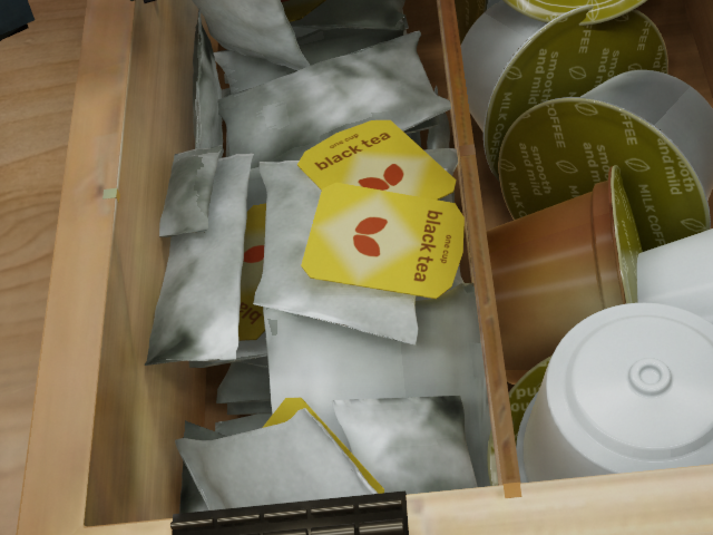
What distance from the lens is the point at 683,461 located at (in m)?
0.195

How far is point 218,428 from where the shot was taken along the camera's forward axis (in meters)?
0.263

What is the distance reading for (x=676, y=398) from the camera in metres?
0.199

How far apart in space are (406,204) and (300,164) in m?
0.029

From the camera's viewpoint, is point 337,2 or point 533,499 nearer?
point 533,499

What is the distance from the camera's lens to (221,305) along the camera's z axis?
23.3cm

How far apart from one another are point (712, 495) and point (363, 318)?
0.263ft

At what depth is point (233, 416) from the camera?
0.277m

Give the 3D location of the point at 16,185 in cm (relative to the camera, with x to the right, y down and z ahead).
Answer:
(-9.8, -2.4, 33.8)

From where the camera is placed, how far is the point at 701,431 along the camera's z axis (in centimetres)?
19.5

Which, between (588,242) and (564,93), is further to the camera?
(564,93)

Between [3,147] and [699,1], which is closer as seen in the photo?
[699,1]

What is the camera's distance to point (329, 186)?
24.7 centimetres

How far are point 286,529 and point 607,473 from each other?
0.183 feet

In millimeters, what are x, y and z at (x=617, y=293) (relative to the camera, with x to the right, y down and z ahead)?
(52, 5, 235)

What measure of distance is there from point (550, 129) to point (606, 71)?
29 millimetres

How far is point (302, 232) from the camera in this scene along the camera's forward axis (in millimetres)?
248
